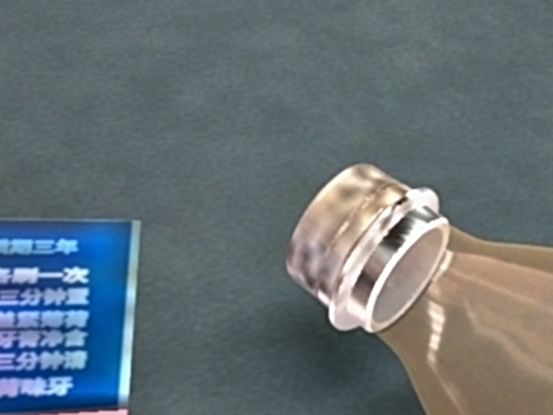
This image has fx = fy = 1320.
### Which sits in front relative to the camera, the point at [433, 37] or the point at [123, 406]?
the point at [123, 406]

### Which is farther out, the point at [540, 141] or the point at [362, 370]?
the point at [540, 141]

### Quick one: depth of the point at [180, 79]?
34.0 cm

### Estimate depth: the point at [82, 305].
21.1 cm

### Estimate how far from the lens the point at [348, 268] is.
24.2 cm

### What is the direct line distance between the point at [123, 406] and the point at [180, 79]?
15.5 cm

